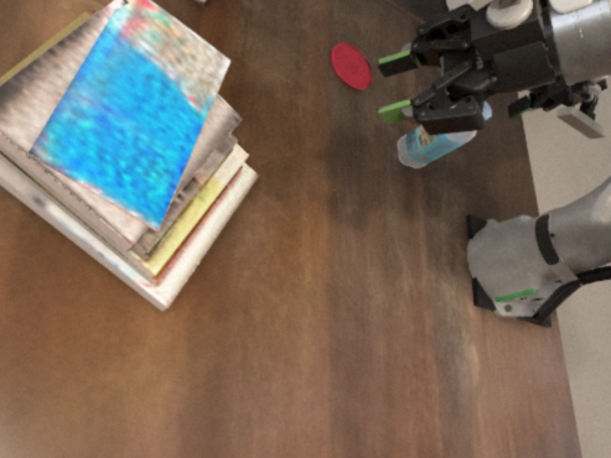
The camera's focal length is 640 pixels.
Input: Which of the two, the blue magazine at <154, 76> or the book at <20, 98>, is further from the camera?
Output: the blue magazine
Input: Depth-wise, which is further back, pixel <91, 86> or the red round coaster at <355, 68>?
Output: the red round coaster at <355, 68>
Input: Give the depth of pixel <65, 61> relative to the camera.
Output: about 0.696 m
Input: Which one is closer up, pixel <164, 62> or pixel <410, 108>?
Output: pixel <410, 108>
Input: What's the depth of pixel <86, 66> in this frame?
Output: about 0.706 m
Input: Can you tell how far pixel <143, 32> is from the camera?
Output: about 0.767 m
